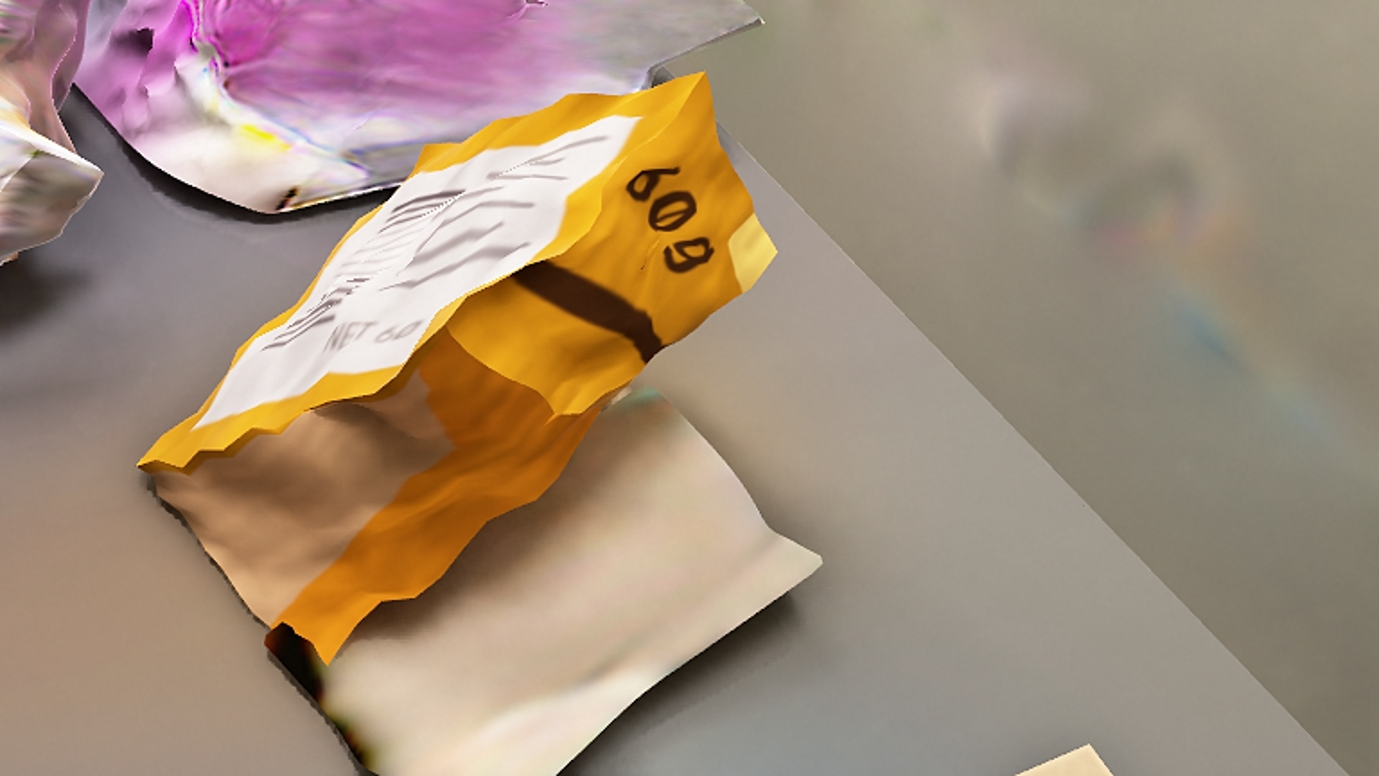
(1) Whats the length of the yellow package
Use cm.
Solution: I'd put the yellow package at 13.4 cm.
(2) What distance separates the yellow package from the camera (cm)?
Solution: That's 18.4 cm.
